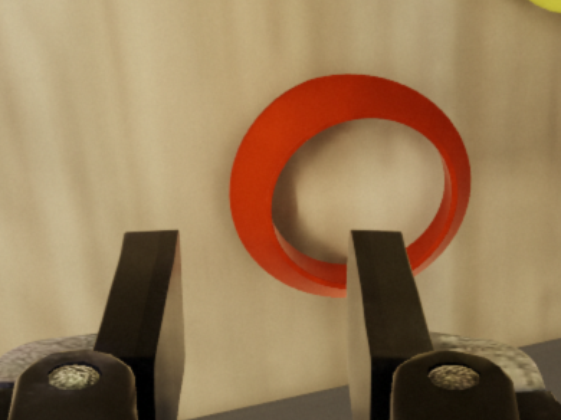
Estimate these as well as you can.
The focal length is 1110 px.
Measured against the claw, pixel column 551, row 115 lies right.
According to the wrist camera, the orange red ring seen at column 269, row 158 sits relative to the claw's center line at 0.7 cm up.
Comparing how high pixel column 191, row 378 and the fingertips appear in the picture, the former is lower.
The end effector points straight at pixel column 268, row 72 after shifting 0.1 cm right and 2.0 cm up.
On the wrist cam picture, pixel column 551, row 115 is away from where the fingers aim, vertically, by 1.2 cm up.
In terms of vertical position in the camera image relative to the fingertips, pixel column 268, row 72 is further up.
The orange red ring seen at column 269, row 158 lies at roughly 18.9 cm from the camera.
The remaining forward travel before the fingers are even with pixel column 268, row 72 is 4.4 cm.
